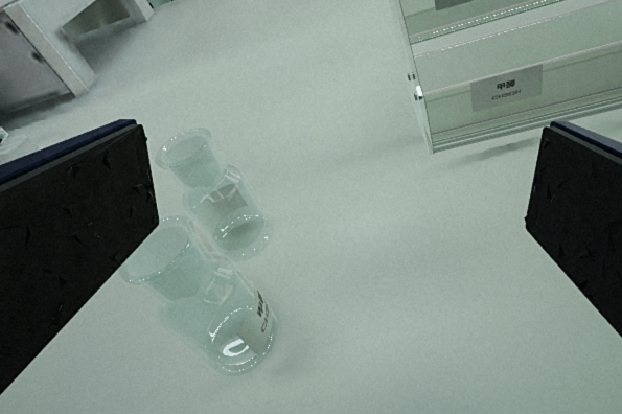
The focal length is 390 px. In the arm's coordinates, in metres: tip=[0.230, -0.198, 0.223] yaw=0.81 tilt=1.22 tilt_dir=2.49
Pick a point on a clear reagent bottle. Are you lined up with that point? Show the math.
Clear reagent bottle: at (168, 269)
Spot straight below the gripper: (426, 396)
Gap right in the image ≈ -0.088 m
Gap up in the image ≈ 0.024 m
Image right, in the arm's axes = (cos(yaw), sin(yaw)) = (cos(0.81), sin(0.81)) = (0.689, 0.724)
Image up, in the arm's axes = (-sin(yaw), cos(yaw)) = (-0.724, 0.689)
Move = gap right · image right + gap up · image up = -0.088 · (0.689, 0.724) + 0.024 · (-0.724, 0.689) = (-0.078, -0.047) m
Target = tip + move = (0.230, -0.198) + (-0.078, -0.047) = (0.152, -0.245) m
Length of the move = √((-0.078)² + (-0.047)²) = 0.091 m
Lined up (within 0.02 m)? 0.091 ≥ 0.02, so no
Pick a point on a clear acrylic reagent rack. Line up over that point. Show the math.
Clear acrylic reagent rack: at (492, 70)
Spot straight below the gripper: (426, 396)
Gap right in the image ≈ 0.091 m
Gap up in the image ≈ 0.222 m
Image right, in the arm's axes = (cos(yaw), sin(yaw)) = (cos(0.81), sin(0.81)) = (0.689, 0.724)
Image up, in the arm's axes = (-sin(yaw), cos(yaw)) = (-0.724, 0.689)
Move = gap right · image right + gap up · image up = 0.091 · (0.689, 0.724) + 0.222 · (-0.724, 0.689) = (-0.098, 0.219) m
Target = tip + move = (0.230, -0.198) + (-0.098, 0.219) = (0.132, 0.021) m
Length of the move = √((-0.098)² + 0.219²) = 0.240 m
Lined up before moving (within 0.02 m)? 0.240 ≥ 0.02, so no
